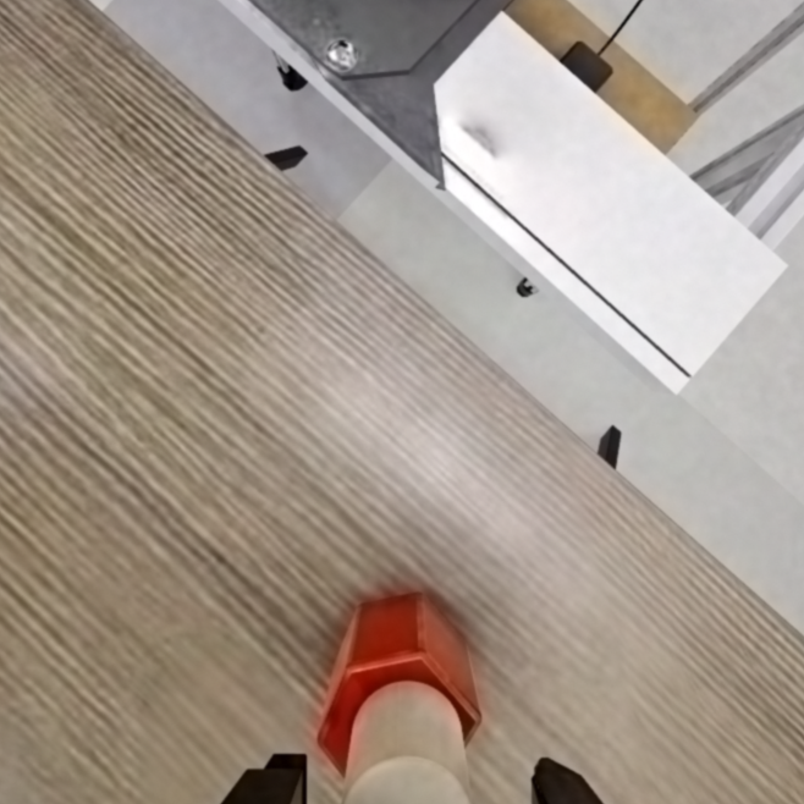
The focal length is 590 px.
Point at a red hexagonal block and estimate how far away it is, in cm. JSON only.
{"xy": [406, 621], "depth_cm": 17.4}
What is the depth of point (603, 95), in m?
0.766
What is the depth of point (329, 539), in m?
0.196
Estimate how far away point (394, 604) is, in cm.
18.8
